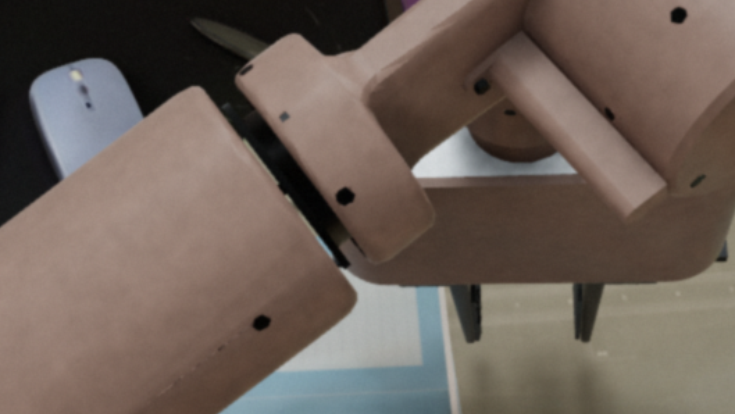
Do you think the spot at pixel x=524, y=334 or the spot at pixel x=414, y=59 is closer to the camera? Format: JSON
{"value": "spot at pixel x=414, y=59"}
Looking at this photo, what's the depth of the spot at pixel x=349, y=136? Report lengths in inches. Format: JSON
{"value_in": 12.8}
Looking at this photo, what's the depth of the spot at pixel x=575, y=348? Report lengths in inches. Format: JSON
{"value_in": 28.1}
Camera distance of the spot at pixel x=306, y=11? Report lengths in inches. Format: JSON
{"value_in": 37.2}
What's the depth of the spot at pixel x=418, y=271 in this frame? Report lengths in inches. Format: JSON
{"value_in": 22.2}
